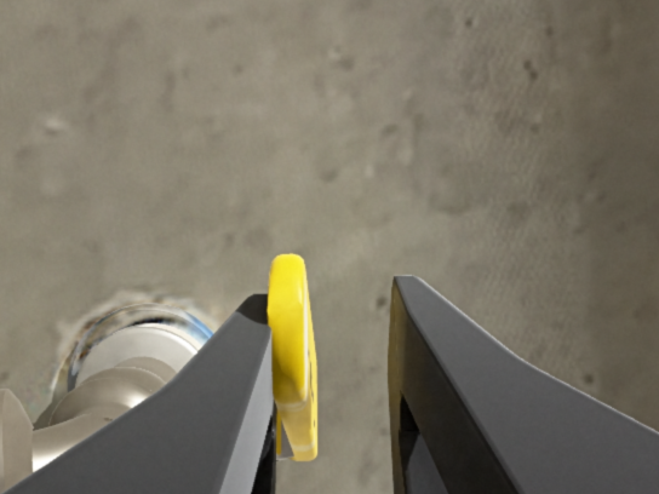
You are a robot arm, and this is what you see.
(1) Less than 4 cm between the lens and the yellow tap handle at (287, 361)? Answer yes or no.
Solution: No.
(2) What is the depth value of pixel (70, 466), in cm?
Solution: 6.9 cm.
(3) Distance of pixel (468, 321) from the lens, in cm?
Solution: 9.6 cm.
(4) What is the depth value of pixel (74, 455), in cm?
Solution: 7.0 cm.
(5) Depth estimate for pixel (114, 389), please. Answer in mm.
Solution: 179 mm.
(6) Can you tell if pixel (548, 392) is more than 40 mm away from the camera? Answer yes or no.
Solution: Yes.
